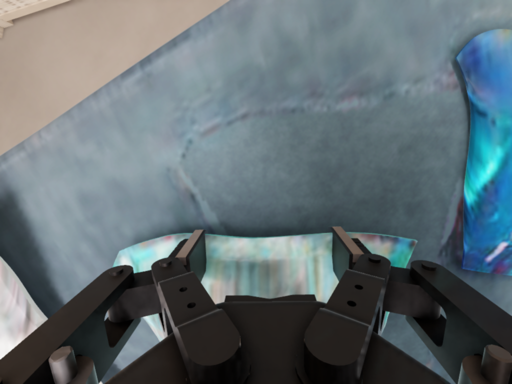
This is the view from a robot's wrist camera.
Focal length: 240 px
1. What tool-frame translation puts the tip on point (503, 262)? Give it in centimetres. A rough figure will do. Use a full sentence.
Your fingertips get to point (503, 262) if you move the hand 15 centimetres to the right, 2 centimetres down and 1 centimetre forward.
2. How far across, left or right, is point (468, 268) from the jaws? Give it in centimetres. A rough figure will do. Use a full sentence.
The lateral shift required before the jaws line up with point (468, 268) is 13 centimetres to the right.
3. How far do I shift left or right to line up with point (472, 66)? Give it in centimetres. A rough figure will do. Use a full sentence.
The sideways correction needed to align the end effector with point (472, 66) is 11 centimetres to the right.
